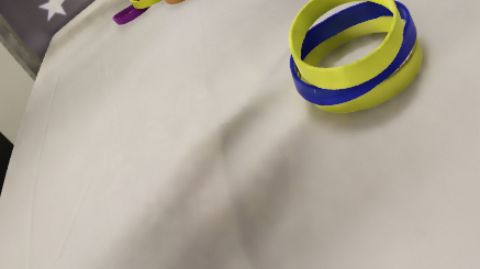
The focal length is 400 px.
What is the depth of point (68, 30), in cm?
79.9
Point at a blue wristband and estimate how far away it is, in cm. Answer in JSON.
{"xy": [409, 31], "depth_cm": 18.9}
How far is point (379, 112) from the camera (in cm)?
18.7
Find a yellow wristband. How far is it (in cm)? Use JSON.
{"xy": [379, 63], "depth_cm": 17.4}
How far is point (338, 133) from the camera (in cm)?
19.0
